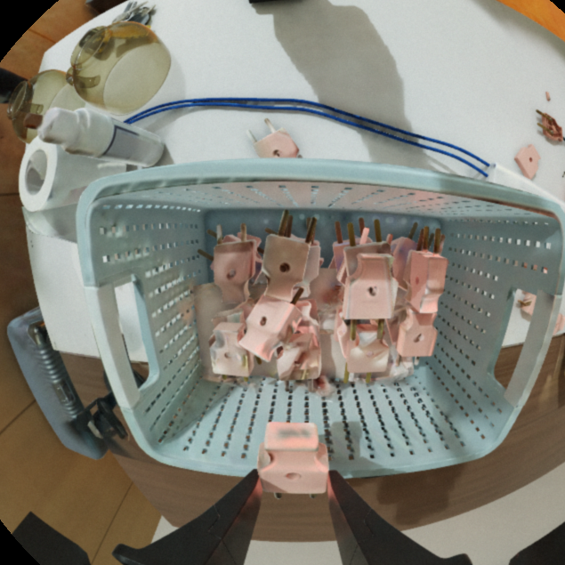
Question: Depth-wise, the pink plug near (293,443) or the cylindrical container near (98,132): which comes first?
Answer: the pink plug

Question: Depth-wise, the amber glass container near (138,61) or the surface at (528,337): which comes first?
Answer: the surface at (528,337)

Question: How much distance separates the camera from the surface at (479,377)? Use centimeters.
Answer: 15.4 centimeters

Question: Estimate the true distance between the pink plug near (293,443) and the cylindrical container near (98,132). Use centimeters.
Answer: 21.6 centimeters

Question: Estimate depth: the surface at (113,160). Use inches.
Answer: 6.7 inches

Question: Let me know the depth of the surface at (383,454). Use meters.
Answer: 0.142 meters

